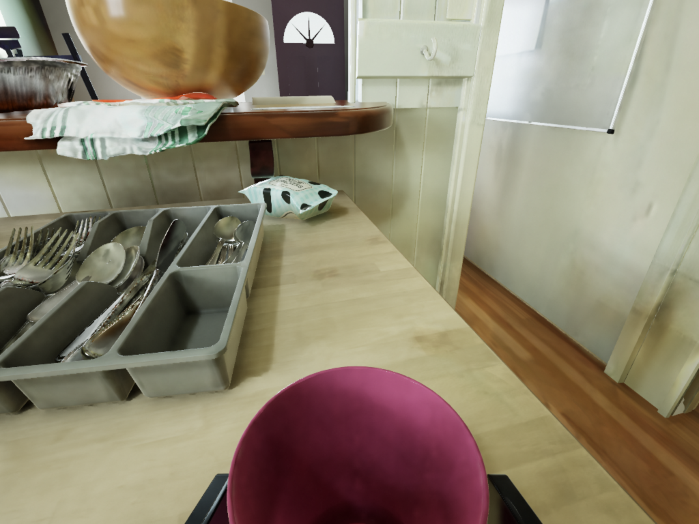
- Please estimate how far the fork located at (39, 274) lies from the spotted packet located at (293, 190).
- Roughly 12.0 in.
- From this vantage point, how far off is the fork located at (39, 274)?
- Roughly 13.1 in.
- Find the distance between the spotted packet located at (293, 190) and the camera.
- Roughly 20.1 in.
- Depth estimate for the spoon located at (230, 224), please.
- Roughly 18.3 in.
- Along the viewing direction, how far away is the striped cloth located at (109, 132)?
- Roughly 17.2 in.
- Tell me: point (202, 340) or point (351, 461), which is nearer the camera?
- Point (351, 461).
- Work out how far point (202, 340) is from point (24, 373).
- Roughly 4.3 in.
